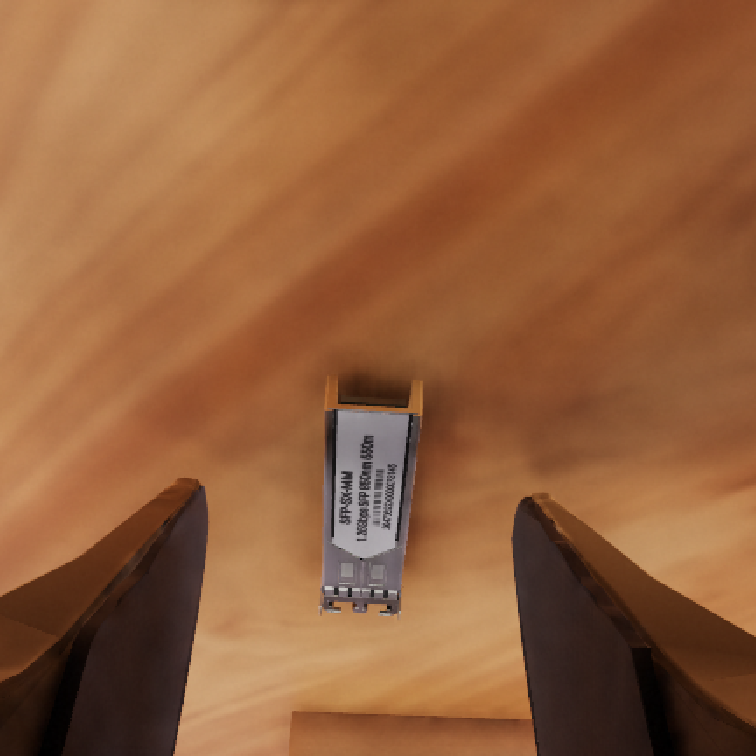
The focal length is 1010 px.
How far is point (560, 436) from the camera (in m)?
0.15
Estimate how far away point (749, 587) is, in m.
0.18
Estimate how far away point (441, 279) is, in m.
0.13
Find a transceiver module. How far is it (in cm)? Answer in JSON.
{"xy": [354, 504], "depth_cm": 15.2}
